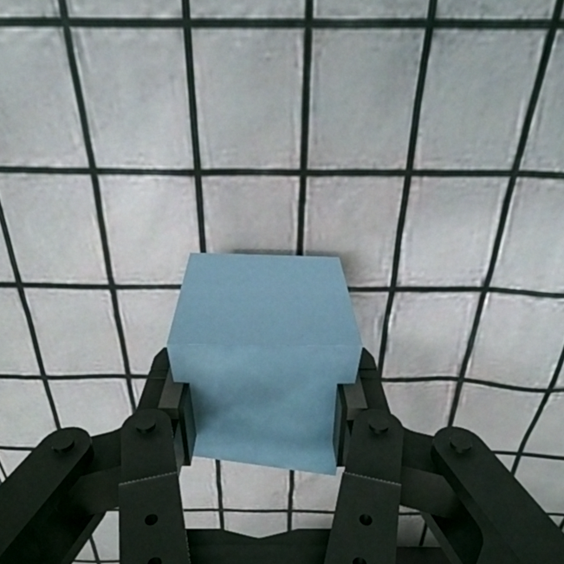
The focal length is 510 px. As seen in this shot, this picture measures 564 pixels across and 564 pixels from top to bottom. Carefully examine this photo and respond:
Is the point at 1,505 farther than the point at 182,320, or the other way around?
the point at 182,320

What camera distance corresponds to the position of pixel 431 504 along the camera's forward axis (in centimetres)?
12.3

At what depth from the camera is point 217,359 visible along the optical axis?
0.440 ft

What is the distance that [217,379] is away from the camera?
13.8 centimetres

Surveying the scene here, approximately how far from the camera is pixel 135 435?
0.121 m

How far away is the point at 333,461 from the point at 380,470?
4.3 centimetres

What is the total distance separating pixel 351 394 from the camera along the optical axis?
0.136 metres

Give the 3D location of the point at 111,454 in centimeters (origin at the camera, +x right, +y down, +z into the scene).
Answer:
(-4.1, 4.2, 12.2)

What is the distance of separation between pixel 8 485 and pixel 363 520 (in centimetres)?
7.5

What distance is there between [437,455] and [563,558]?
3.0 cm

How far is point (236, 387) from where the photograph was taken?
0.139m

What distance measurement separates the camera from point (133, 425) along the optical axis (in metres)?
0.124

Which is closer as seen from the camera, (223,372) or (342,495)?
(342,495)

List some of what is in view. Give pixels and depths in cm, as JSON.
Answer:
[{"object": "light blue cube", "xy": [257, 383], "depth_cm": 13.9}]

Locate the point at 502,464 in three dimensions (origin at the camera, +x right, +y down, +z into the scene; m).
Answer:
(0.049, 0.041, 0.115)

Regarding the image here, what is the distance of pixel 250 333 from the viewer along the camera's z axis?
13.7 centimetres

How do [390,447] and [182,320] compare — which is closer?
[390,447]

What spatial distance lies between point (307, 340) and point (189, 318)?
3.4cm
